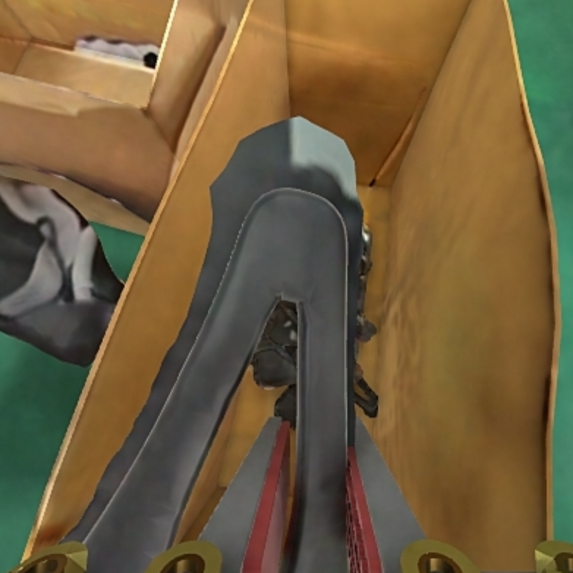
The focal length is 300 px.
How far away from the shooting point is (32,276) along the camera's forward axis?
471 millimetres

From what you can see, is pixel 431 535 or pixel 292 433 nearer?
pixel 431 535

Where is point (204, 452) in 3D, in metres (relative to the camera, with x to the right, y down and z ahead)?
(-0.018, 0.040, 0.082)

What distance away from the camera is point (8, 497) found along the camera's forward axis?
0.756 metres

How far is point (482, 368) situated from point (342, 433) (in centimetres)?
29.0

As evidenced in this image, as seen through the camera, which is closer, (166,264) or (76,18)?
(166,264)

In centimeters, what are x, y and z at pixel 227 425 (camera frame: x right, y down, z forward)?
(-10.7, 28.5, 68.3)

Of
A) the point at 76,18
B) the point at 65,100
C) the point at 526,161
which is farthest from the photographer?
the point at 76,18

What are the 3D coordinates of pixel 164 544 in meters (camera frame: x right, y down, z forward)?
(-0.029, 0.066, 0.089)

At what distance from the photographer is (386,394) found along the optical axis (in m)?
0.609

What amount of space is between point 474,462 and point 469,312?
15.2 cm

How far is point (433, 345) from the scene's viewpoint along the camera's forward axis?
432mm

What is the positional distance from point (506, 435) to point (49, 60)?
1.581 metres

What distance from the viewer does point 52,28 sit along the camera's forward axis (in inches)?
40.78

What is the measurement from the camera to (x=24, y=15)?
3.361ft

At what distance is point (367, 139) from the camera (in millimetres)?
663

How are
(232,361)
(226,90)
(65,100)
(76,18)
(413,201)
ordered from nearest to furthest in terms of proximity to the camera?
(232,361) < (226,90) < (65,100) < (413,201) < (76,18)

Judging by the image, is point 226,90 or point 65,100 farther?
point 65,100

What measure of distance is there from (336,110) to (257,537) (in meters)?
0.705

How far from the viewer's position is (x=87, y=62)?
3.457 ft

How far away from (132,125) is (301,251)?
1.202ft

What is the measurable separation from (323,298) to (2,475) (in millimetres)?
998

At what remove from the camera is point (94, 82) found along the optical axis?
1026 millimetres
